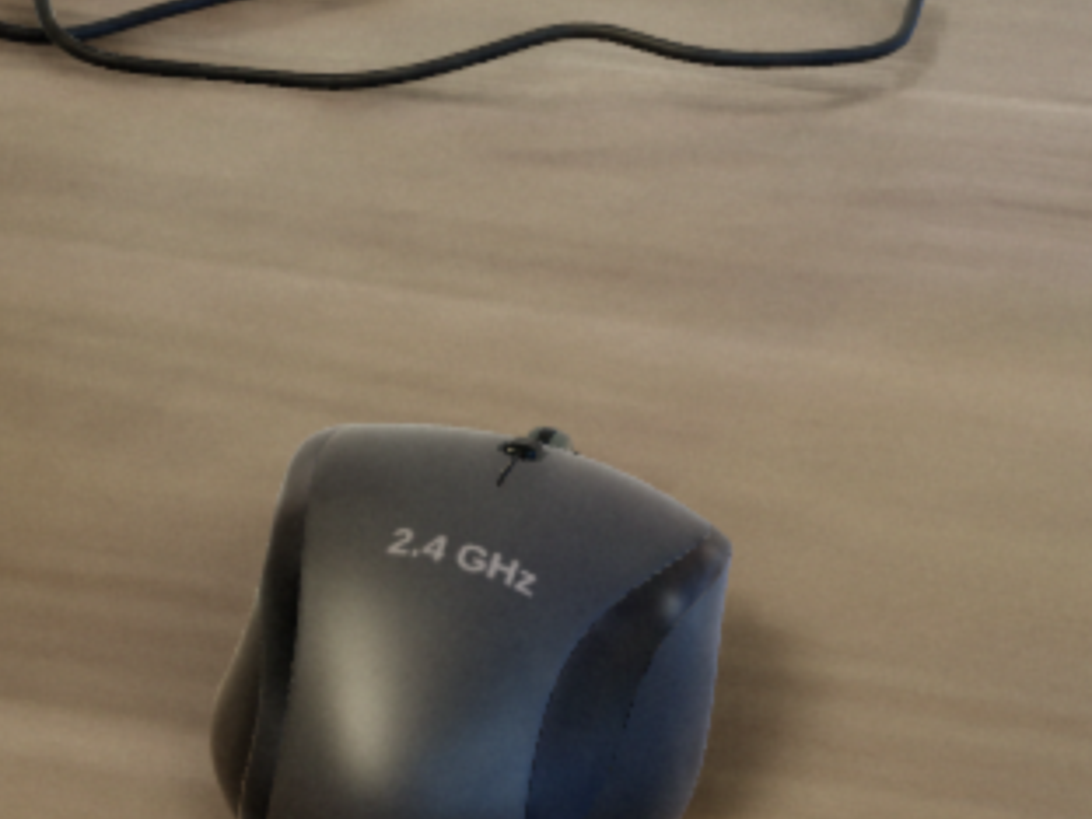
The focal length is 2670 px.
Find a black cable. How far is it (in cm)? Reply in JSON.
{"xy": [586, 33], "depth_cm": 63.4}
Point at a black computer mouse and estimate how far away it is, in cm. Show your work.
Location: (477, 684)
Edge pixels: (238, 641), (713, 702)
Span in the image = sqrt((713 - 238)**2 + (702 - 641)**2) = 479 px
True span ~ 6.4 cm
Depth = focal length * true span / span in the image = 2670 * 6.4 / 479 = 35.7 cm
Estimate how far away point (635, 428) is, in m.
0.474
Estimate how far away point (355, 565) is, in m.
0.350
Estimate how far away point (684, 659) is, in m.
0.356
